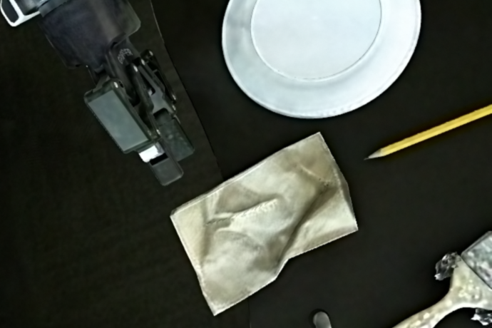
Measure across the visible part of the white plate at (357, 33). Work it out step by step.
True size: about 19.0 cm
Edge pixels: (222, 26), (420, 26)
Size in the image = 420 - 222 = 198 px
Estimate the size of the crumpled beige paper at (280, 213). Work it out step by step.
True size: about 15.9 cm
Edge pixels: (191, 263), (344, 178)
Size in the image = sqrt((344 - 191)^2 + (263 - 178)^2) = 175 px
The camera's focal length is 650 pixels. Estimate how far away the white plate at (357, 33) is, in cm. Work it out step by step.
Depth = focal length * true size / size in the image = 650 * 19.0 / 198 = 62.4 cm
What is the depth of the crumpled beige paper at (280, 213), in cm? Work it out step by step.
Depth = focal length * true size / size in the image = 650 * 15.9 / 175 = 59.1 cm
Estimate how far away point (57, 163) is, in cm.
149.3
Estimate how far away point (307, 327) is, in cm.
56.1
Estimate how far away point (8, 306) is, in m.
1.441
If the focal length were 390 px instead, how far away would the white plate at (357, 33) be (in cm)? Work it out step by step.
Depth = focal length * true size / size in the image = 390 * 19.0 / 198 = 37.4 cm
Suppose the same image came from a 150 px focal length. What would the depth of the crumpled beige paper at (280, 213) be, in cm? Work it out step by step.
Depth = focal length * true size / size in the image = 150 * 15.9 / 175 = 13.6 cm
